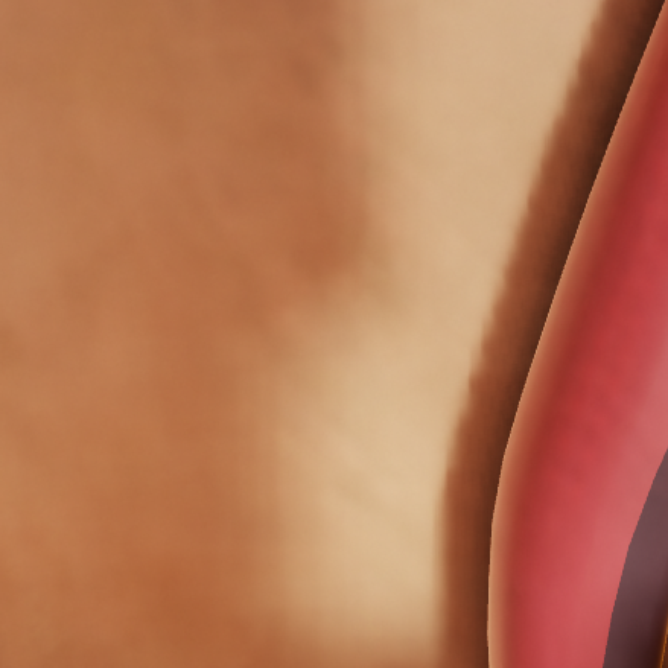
Give me the depth of the point at column 531, row 6. Give it in meters. Roughly is fine. Return JSON.
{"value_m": 0.09}
Roughly how far is the point at column 361, row 610 from the point at column 180, row 334 in the actual scene (meters)? Roughly is fine. Return JSON.
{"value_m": 0.03}
Range to the point at column 72, row 466 (meters)? Roughly is fine. Return JSON.
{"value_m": 0.10}
From the camera, how far is the point at column 250, row 528 (meters)? Roughly is fine. Return JSON.
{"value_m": 0.10}
how far away is the point at column 361, row 610 from the camera in this shot
Give it in meters. Roughly is fine. Return JSON.
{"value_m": 0.11}
How far off is the point at column 87, row 236 from the point at column 416, row 286 (meters)? Roughly is fine. Return JSON.
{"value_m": 0.03}
Estimate, in the real 3D scene, the distance from the point at column 72, row 466 to the point at column 250, row 528. Give it in meters. Roughly is fine. Return JSON.
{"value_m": 0.02}
